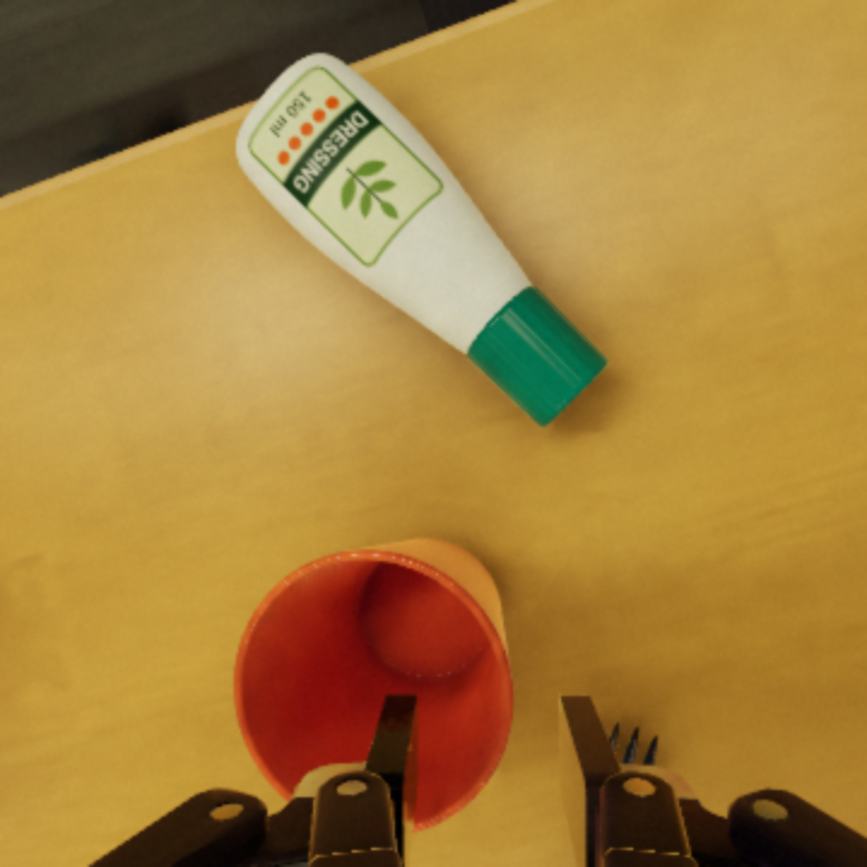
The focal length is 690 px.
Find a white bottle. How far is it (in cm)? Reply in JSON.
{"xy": [328, 162], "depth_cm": 22.7}
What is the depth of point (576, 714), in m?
0.143
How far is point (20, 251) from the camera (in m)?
0.290
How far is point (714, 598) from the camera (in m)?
0.255
